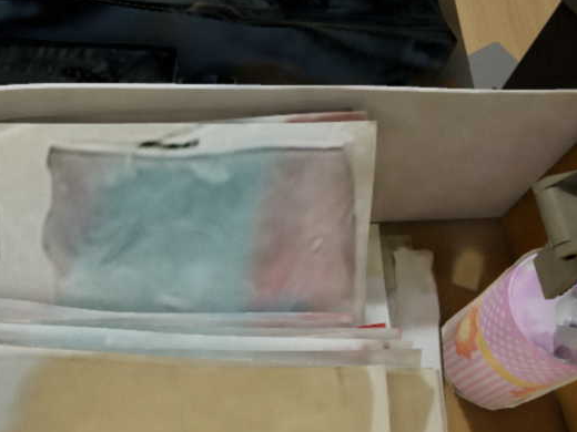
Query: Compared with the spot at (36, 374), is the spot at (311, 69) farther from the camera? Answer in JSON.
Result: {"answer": true}
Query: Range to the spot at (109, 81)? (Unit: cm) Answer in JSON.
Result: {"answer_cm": 44.7}
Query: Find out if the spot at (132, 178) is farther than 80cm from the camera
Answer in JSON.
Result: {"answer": false}
